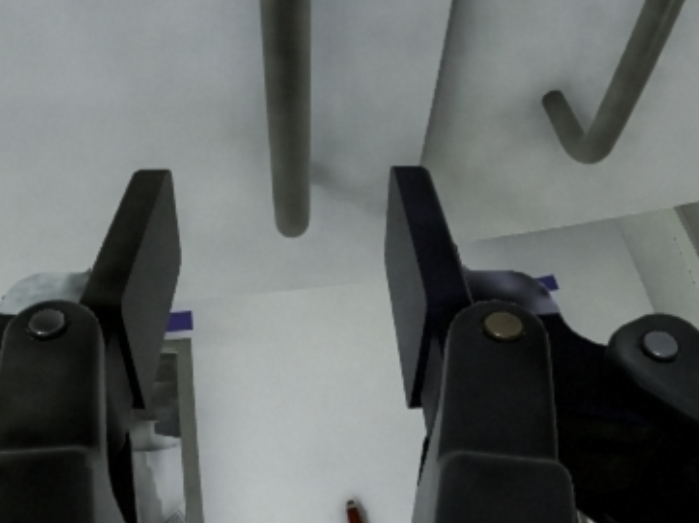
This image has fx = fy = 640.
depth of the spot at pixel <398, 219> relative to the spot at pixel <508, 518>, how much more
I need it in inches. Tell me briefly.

Around 2.1 in, I think.

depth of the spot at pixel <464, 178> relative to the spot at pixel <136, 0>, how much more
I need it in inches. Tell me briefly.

Around 3.6 in, I think.

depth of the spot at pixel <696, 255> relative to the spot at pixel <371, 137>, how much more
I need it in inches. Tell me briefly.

Around 20.9 in, I think.

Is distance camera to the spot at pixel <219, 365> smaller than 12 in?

No.

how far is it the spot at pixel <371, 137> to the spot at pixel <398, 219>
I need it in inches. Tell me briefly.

Around 2.5 in, point to point.

